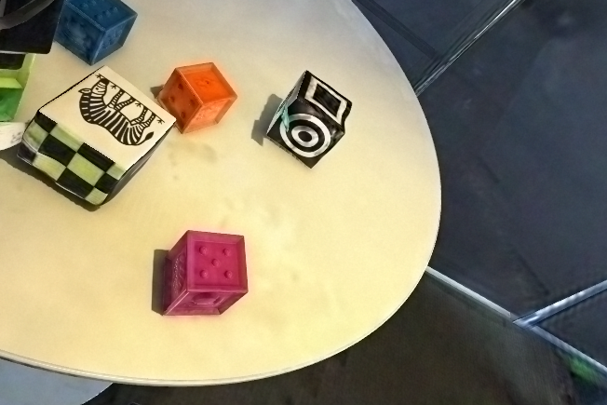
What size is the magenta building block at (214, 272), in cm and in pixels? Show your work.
Real size ≈ 7.7 cm
Opposite edges: (163, 272), (246, 272)
Size in the image = 246 - 163 = 83 px
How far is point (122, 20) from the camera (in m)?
0.481
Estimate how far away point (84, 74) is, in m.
0.479
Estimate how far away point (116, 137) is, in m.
0.367
